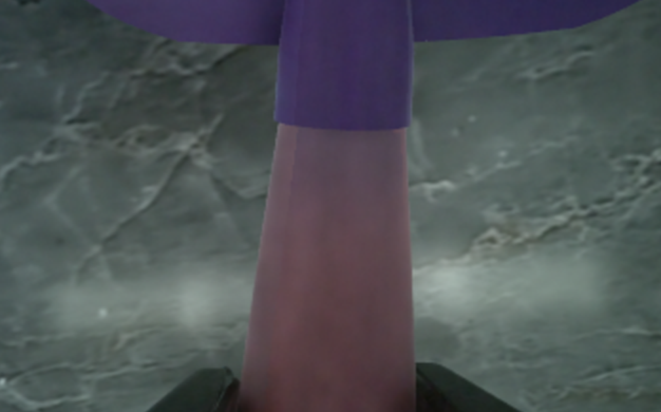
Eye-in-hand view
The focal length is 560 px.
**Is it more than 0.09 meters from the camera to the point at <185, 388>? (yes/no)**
no

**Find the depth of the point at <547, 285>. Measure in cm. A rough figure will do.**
Roughly 14 centimeters.

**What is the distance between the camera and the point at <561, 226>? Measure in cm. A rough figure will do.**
13 centimeters.

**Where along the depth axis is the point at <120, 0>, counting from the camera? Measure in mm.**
Maybe 57 millimeters.

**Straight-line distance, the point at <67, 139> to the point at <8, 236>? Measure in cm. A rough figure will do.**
It's about 3 centimeters.

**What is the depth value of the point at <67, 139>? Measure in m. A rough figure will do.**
I'd say 0.12 meters.

